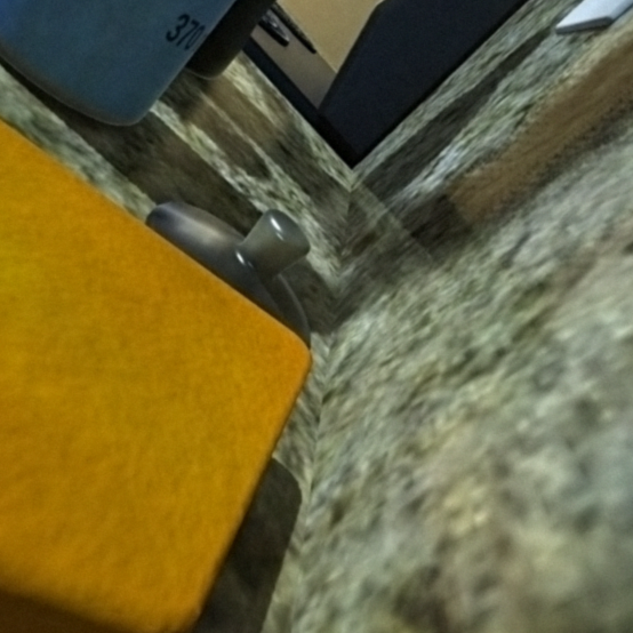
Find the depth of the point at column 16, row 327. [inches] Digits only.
2.1
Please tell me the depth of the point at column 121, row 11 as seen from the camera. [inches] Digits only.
5.5
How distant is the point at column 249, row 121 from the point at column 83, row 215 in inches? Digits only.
10.3
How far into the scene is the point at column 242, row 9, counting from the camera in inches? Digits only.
10.7
